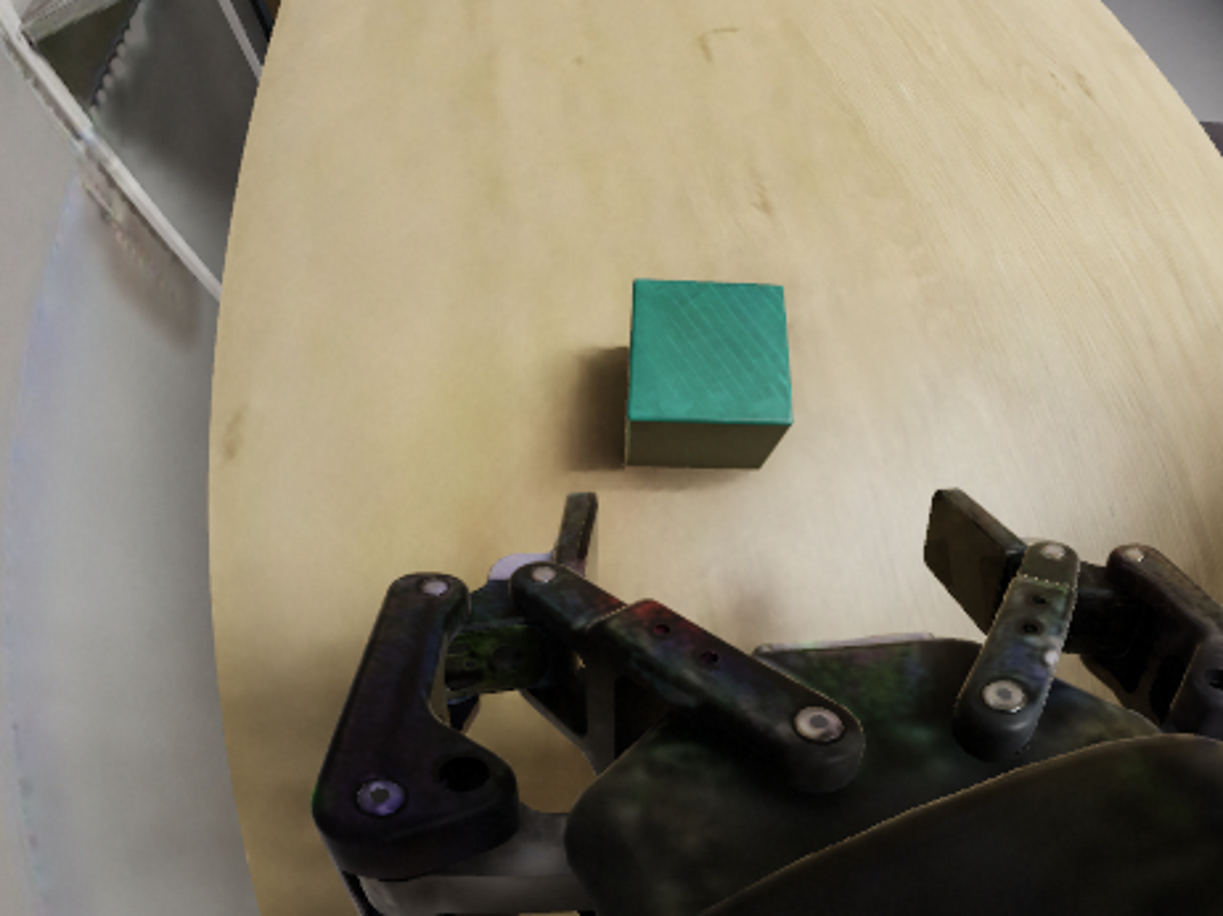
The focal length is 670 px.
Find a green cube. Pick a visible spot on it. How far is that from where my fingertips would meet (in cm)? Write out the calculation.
Where the fingertips would meet: at (762, 507), depth ≈ 17.0 cm
Green cube: at (692, 366), depth ≈ 20.4 cm
Forward = object depth - fingertip depth = 20.4 - 17.0 = 3.4 cm
Right of the fingertips ≈ -1.5 cm
Down from the fingertips ≈ -3.7 cm
Total distance = sqrt(forward^2 + right^2 + down^2) = sqrt(3.4^2 + (-1.5)^2 + (-3.7)^2) = 5.2 cm
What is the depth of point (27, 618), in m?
0.391
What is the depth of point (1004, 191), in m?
0.303
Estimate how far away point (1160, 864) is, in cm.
2.3
